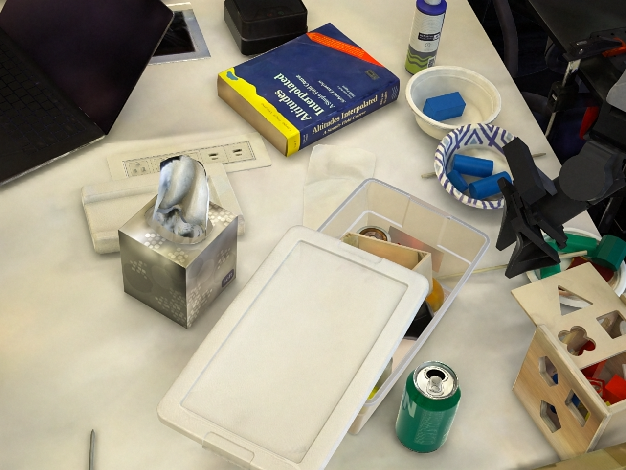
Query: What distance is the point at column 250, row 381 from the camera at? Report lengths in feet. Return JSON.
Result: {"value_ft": 3.9}
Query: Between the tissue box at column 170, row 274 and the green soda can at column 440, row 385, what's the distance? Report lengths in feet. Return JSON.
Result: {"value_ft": 1.2}
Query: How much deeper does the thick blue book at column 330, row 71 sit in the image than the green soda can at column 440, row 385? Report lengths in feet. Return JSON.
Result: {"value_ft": 1.6}
